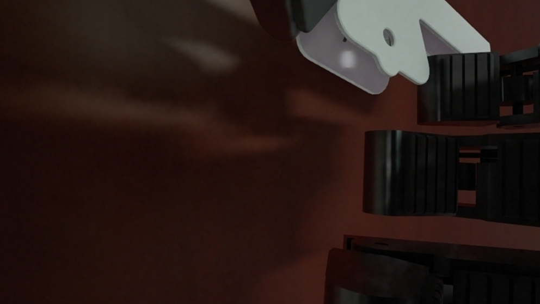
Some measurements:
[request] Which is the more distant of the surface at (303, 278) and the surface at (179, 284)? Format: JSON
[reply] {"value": "surface at (303, 278)"}
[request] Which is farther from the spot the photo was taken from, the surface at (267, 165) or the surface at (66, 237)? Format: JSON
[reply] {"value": "surface at (267, 165)"}
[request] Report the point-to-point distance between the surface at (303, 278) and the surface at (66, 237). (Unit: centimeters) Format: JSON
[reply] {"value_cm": 11.6}
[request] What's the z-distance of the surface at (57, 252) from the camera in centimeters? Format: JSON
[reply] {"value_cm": 12.4}
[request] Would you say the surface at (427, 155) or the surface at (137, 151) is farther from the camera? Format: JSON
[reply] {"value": "surface at (137, 151)"}
